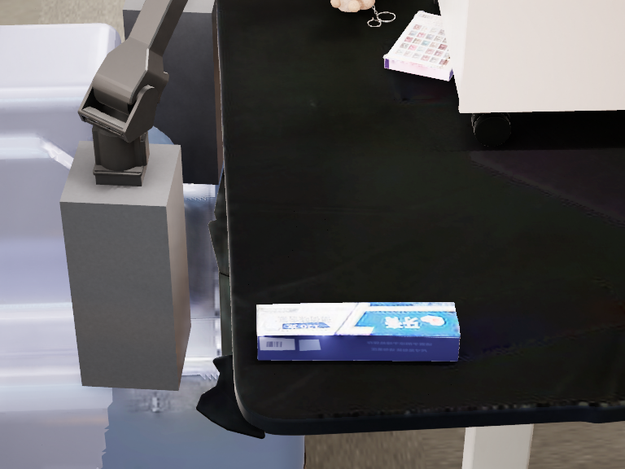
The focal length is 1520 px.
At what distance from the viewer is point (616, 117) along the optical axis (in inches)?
84.44

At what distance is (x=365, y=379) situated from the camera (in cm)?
172.5

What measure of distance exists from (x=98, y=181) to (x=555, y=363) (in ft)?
2.16

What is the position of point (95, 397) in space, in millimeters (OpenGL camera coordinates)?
(-316, -238, -2221)

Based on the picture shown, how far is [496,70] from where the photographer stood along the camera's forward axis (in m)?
2.00

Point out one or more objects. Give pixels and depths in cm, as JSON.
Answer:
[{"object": "plush keychain", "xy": [343, 6], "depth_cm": 235.1}, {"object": "toothpaste box", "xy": [343, 343], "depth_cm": 173.2}]

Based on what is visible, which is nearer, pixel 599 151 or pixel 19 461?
pixel 599 151

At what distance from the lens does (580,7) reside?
194.3 centimetres

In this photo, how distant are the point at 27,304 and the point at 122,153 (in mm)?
451

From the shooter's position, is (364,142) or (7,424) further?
(7,424)

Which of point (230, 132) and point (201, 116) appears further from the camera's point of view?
point (201, 116)

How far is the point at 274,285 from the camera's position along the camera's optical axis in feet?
6.08

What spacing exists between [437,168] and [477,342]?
1.136 ft

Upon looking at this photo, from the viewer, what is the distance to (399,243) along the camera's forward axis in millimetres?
1918

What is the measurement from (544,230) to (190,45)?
0.74 m

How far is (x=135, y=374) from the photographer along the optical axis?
7.123ft

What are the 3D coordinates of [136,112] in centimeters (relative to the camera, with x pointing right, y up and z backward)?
(-22.5, 15.5, -194.4)

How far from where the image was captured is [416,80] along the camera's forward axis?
7.281ft
